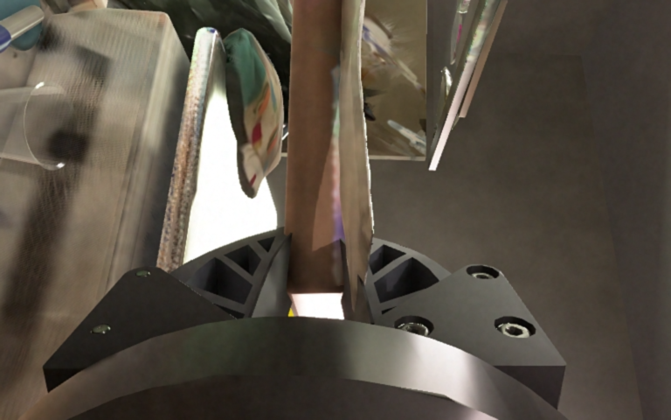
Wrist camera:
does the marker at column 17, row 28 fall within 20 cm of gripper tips no
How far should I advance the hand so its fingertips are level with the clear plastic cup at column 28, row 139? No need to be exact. 15 cm
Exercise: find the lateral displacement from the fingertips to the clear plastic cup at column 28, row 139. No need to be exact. 17 cm left
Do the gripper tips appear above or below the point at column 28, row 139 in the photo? below
